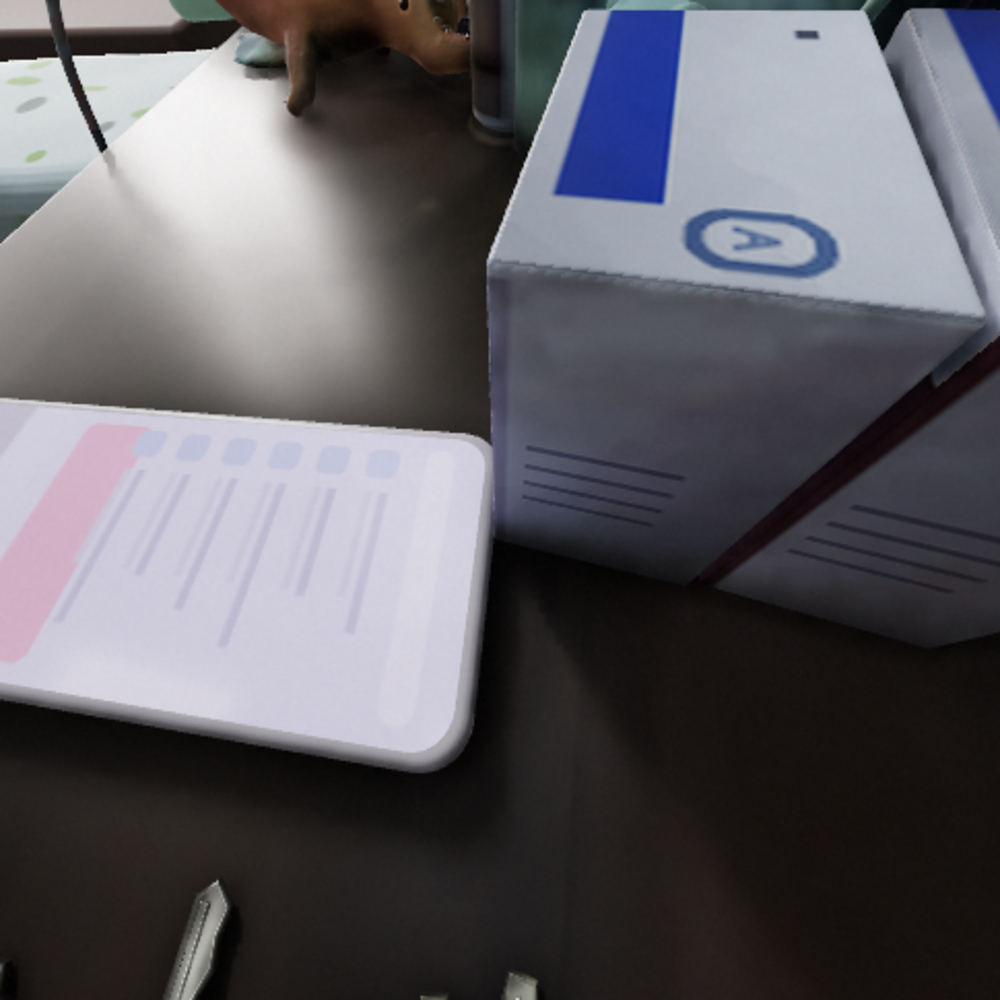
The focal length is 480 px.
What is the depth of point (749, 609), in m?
0.105
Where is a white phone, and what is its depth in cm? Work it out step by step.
Location: (135, 563)
Edge pixels: (124, 721), (157, 410)
Size in pixels = √((157 - 124)² + (721 - 410)²) = 313 px
Actual size ≈ 7.7 cm
Depth = focal length × actual size / size in pixels = 480 × 7.7 / 313 = 11.8 cm
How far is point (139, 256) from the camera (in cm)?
19.3
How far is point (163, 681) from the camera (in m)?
0.097
